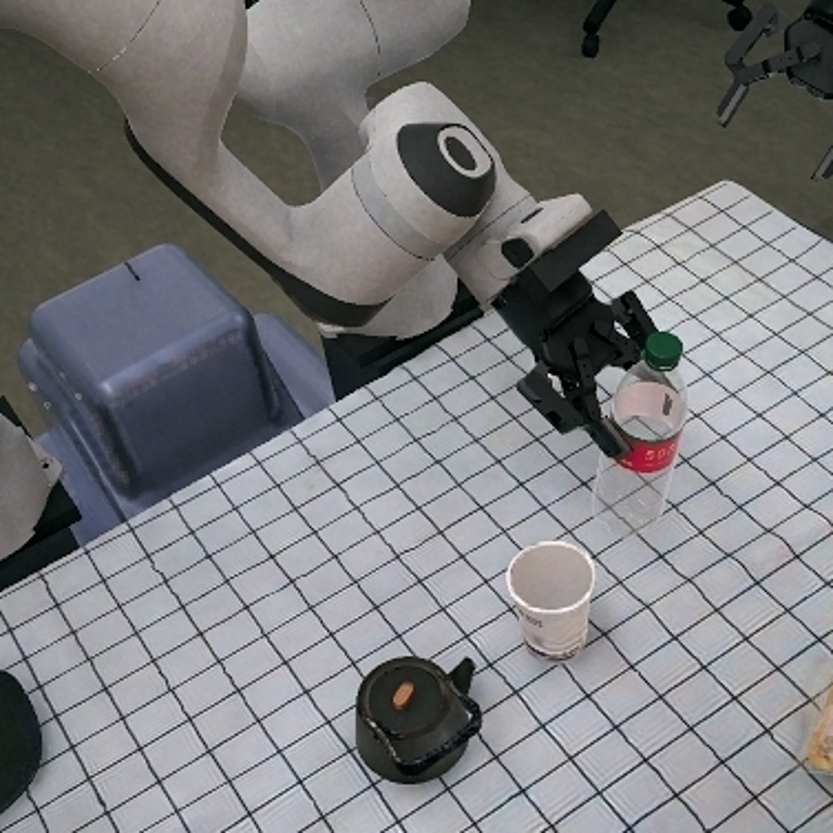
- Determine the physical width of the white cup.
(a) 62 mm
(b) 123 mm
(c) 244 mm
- (a)
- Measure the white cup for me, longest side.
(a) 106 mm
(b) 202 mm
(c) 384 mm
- (a)
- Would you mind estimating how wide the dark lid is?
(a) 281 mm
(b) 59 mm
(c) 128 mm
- (b)
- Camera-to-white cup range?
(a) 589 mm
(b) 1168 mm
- (b)
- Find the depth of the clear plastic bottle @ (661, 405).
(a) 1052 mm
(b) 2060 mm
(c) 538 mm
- (a)
